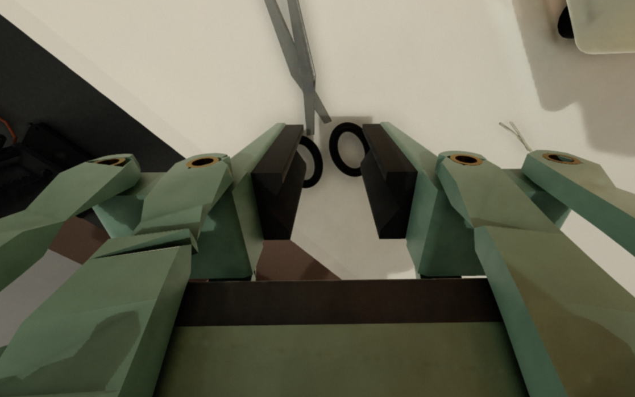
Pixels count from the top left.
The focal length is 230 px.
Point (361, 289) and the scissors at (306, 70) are 10.6 centimeters apart.
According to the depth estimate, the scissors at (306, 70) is 10.4 centimeters from the camera.
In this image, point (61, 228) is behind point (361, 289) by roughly 118.7 centimeters.
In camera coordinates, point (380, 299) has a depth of 2.4 centimeters.
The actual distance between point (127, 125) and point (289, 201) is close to 61.5 centimeters.
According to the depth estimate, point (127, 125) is 51.8 centimeters from the camera.
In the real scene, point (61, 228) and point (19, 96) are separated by 99.8 centimeters, point to point.
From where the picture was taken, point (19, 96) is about 50.3 centimeters away.
